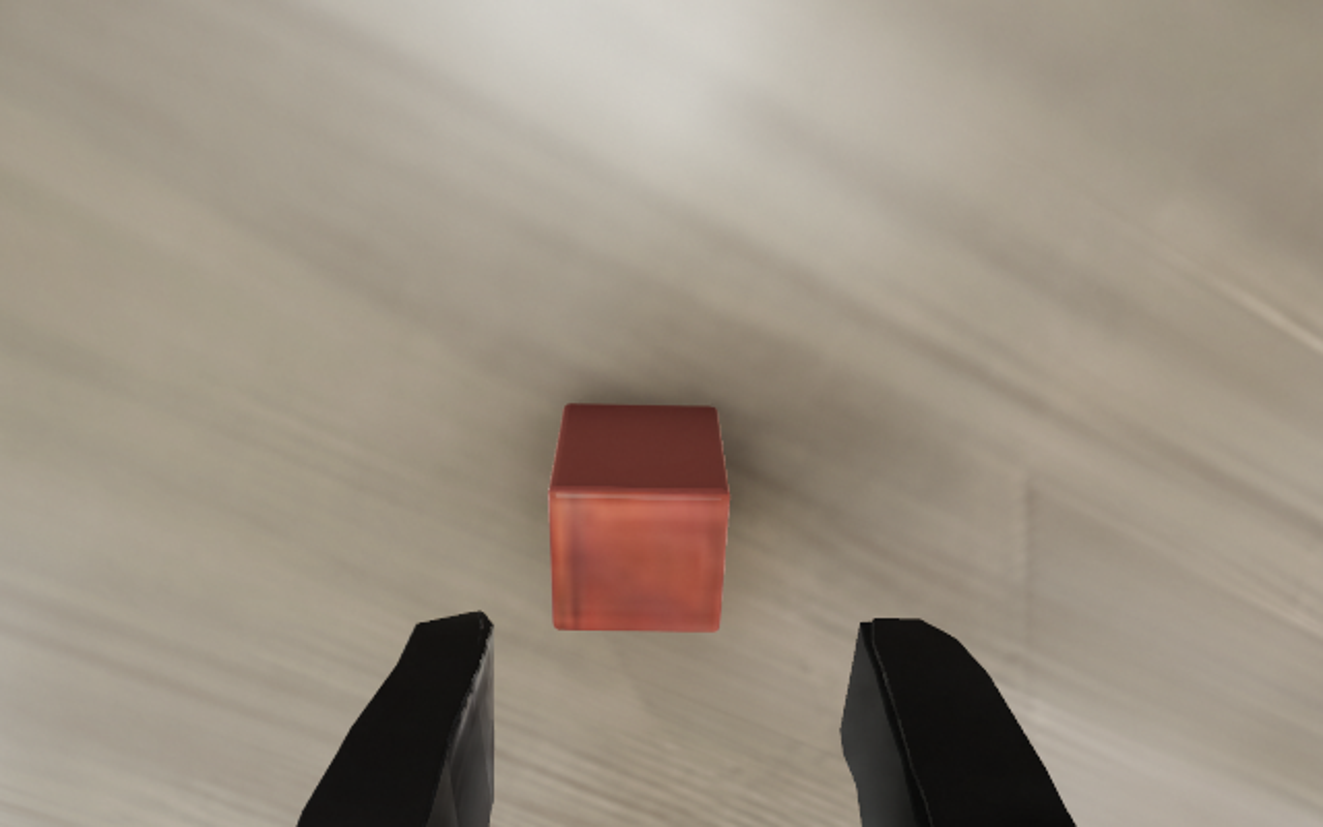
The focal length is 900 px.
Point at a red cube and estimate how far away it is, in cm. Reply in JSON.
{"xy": [617, 524], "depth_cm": 14.5}
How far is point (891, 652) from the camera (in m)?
0.118
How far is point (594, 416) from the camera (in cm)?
16.4
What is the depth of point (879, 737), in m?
0.112
